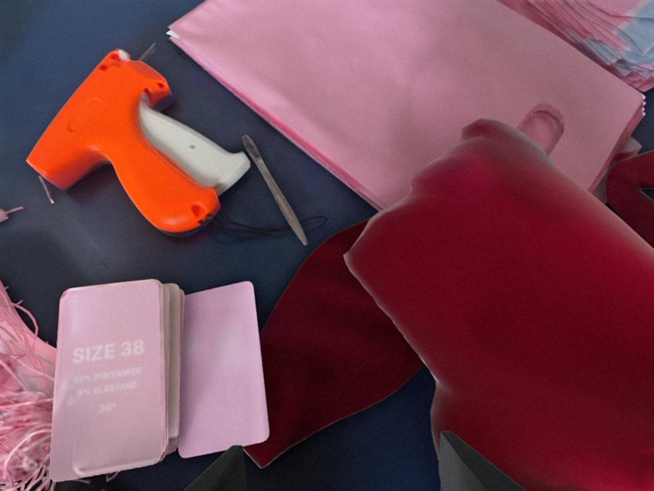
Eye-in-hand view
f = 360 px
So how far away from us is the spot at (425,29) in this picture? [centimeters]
28.1 cm
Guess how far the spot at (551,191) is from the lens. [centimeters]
12.6 cm
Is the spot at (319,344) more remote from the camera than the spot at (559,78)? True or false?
false
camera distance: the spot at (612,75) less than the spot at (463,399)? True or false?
false
